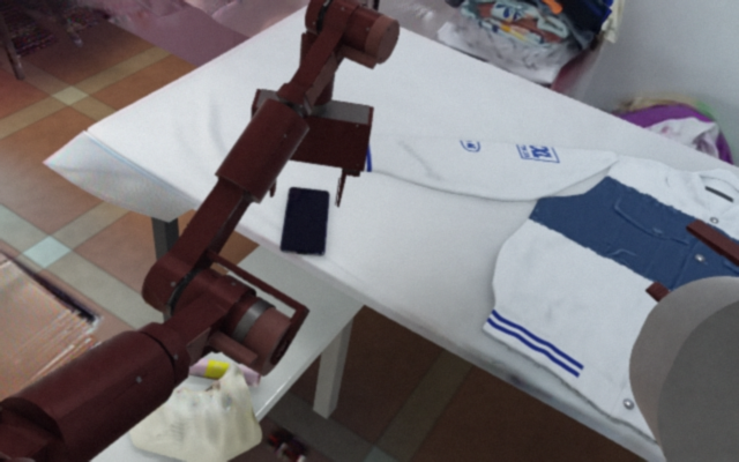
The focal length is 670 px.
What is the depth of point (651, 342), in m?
0.14
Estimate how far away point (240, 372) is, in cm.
113.3
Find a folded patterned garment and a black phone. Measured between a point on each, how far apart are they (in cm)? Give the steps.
Folded patterned garment: pixel (538, 21), depth ≈ 177.0 cm
Black phone: pixel (311, 240), depth ≈ 110.6 cm
Offset in the image plane ≈ 78.4 cm
Depth offset = 177.0 - 110.6 = 66.4 cm
Distance = √(offset in the image plane² + depth offset²) = √(78.4² + 66.4²) = 102.7 cm
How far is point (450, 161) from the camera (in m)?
1.31
